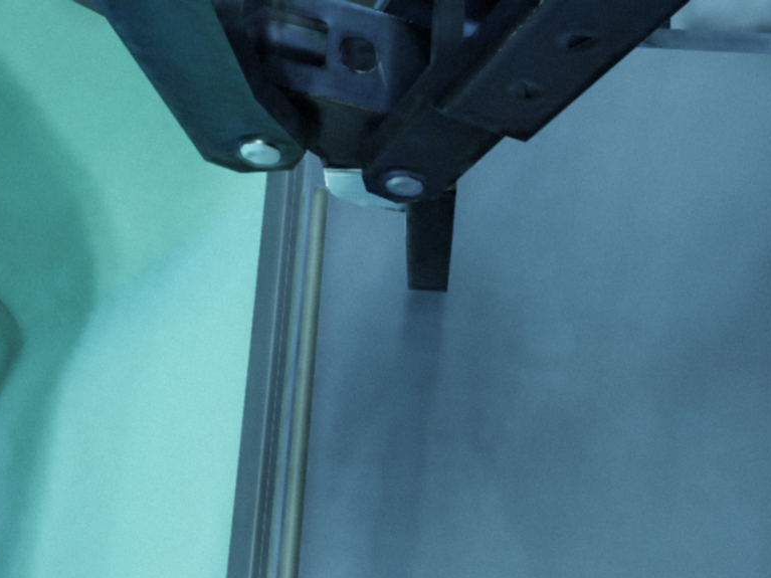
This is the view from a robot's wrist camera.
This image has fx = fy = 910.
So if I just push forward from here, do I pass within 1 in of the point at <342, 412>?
No.
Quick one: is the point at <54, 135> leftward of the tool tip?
Yes.
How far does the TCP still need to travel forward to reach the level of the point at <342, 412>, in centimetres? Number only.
2.4
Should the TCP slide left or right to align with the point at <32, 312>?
left
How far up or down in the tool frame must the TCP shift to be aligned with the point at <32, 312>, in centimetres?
up by 5.6
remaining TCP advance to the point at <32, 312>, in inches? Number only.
6.7
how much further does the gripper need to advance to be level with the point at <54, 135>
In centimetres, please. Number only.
6.5
